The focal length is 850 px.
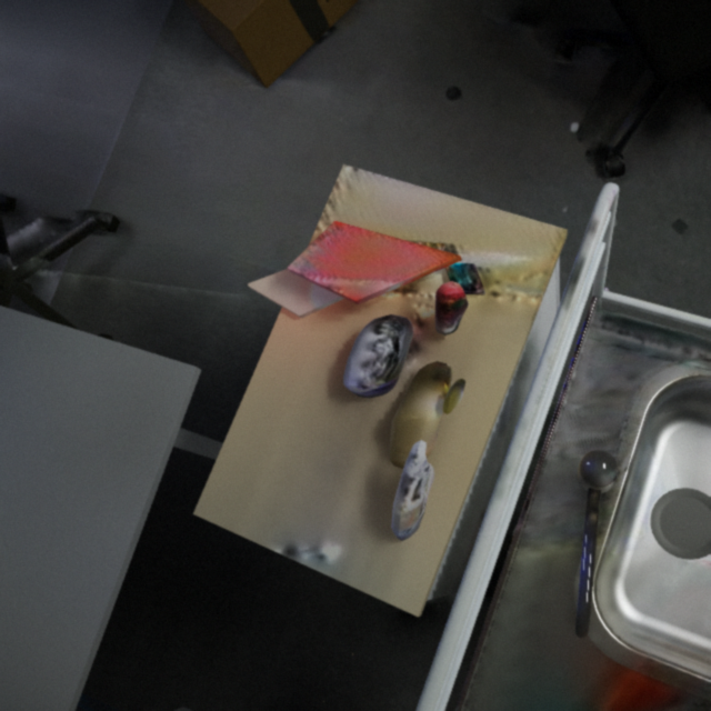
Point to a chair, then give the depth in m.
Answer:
(662, 38), 1.859 m

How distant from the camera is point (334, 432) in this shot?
1368mm

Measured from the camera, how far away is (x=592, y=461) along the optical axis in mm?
1159

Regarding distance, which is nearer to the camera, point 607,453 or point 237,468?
point 607,453

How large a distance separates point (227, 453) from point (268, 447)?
2.82 inches

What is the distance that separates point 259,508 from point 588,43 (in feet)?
5.40

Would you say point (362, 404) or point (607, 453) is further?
point (362, 404)

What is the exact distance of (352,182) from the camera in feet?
4.81

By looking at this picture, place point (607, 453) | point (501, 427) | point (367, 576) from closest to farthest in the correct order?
point (607, 453)
point (367, 576)
point (501, 427)

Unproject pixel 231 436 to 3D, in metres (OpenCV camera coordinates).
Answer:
(-0.205, 0.133, 1.407)

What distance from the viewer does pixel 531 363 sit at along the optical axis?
5.190 ft

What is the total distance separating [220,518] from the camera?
54.25 inches

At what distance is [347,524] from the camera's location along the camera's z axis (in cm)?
132.8

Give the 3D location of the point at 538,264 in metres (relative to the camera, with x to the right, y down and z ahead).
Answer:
(0.292, -0.144, 1.356)

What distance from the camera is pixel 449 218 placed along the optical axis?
1.41 m

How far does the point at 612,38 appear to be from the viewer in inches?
89.60

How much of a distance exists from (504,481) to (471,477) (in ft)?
1.58

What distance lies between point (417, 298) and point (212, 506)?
0.48 meters
